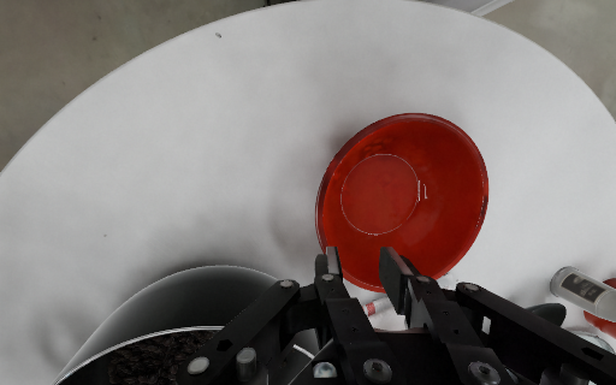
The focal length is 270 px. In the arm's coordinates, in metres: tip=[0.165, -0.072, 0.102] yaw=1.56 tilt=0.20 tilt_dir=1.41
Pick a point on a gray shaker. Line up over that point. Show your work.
Gray shaker: pixel (604, 300)
Spot straight below the gripper: (325, 218)
Offset right in the image ≈ 0.334 m
Offset up in the image ≈ -0.108 m
Image right, in the arm's axes = (cos(yaw), sin(yaw)) = (cos(1.56), sin(1.56)) = (0.011, 1.000)
Image up, in the arm's axes = (-sin(yaw), cos(yaw)) = (-1.000, 0.011)
Move = offset right × image right + offset up × image up = 0.334 × (0.011, 1.000) + (-0.108) × (-1.000, 0.011) = (0.112, 0.333) m
Goal = tip + move = (0.165, -0.072) + (0.112, 0.333) = (0.277, 0.261) m
Length of the move = √(0.112² + 0.333²) = 0.351 m
Lined up already (within 0.02 m)? 0.351 ≥ 0.02, so no
